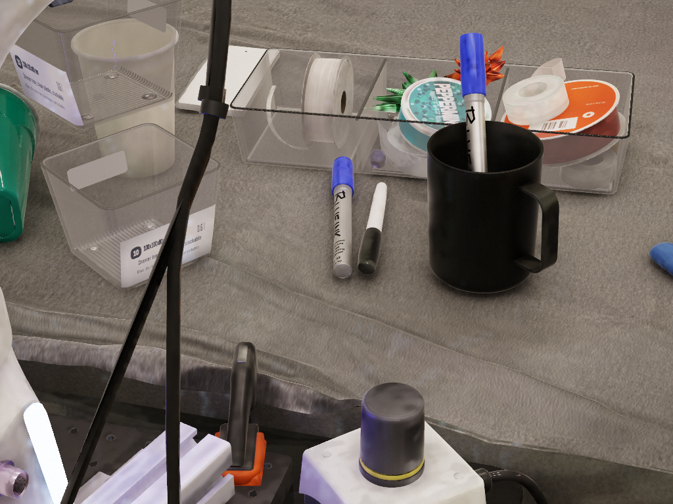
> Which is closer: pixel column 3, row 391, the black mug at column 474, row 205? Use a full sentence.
Looking at pixel column 3, row 391 and the black mug at column 474, row 205, the camera sits closer to pixel column 3, row 391.
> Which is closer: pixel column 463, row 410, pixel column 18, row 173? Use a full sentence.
Looking at pixel column 463, row 410 and pixel column 18, row 173, the camera sits closer to pixel column 463, row 410.
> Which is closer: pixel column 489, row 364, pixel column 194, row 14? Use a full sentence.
Looking at pixel column 489, row 364 and pixel column 194, row 14, the camera sits closer to pixel column 489, row 364.
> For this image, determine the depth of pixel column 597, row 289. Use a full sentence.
From the look of it, pixel column 597, row 289 is 0.985 m from the camera.
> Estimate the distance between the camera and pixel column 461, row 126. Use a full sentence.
Pixel column 461, row 126 lies at roughly 0.984 m from the camera.
